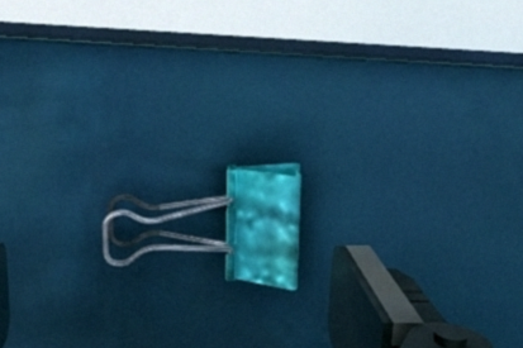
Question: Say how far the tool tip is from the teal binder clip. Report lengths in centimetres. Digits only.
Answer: 4.6

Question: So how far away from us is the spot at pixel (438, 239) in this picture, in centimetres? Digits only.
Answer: 20.3

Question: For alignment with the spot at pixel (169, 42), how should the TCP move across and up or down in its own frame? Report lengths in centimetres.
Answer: 0.1 to the left / 4.7 up

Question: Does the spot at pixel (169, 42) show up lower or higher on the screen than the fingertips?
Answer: higher

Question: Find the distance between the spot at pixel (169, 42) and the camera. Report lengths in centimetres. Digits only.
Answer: 18.2

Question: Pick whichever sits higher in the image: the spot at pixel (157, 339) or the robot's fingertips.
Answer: the robot's fingertips

